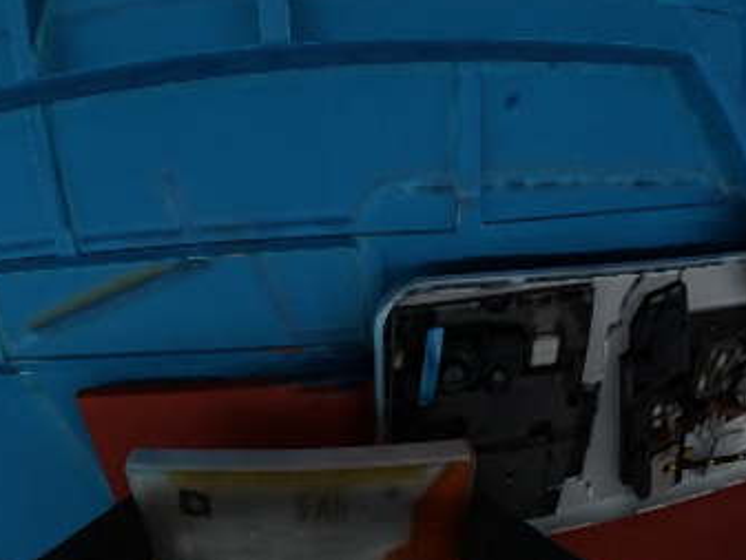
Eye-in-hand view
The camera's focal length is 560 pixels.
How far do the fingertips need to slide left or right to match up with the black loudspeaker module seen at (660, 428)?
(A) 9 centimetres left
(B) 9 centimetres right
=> B
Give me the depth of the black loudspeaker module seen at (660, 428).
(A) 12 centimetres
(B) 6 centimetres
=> A
